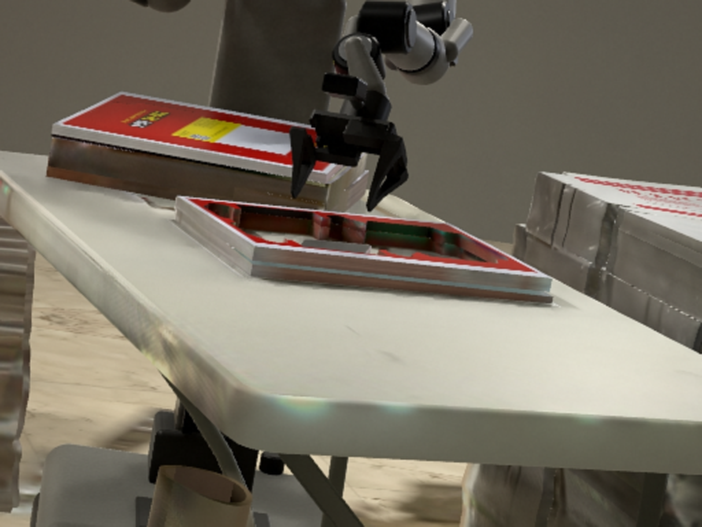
Between pixel x=67, y=463 and pixel x=354, y=139, which is further from where the shot was taken? pixel x=67, y=463
Is distance camera to pixel x=220, y=479 smaller than 1.7 metres? (Y/N) N.
What's the camera depth reading for pixel x=370, y=218 in m? 2.68
How far off is pixel x=697, y=284 from whoever took this picture in m? 2.54
Would you say pixel x=608, y=213 lies more than 5 metres from where the camera is? (Y/N) N.
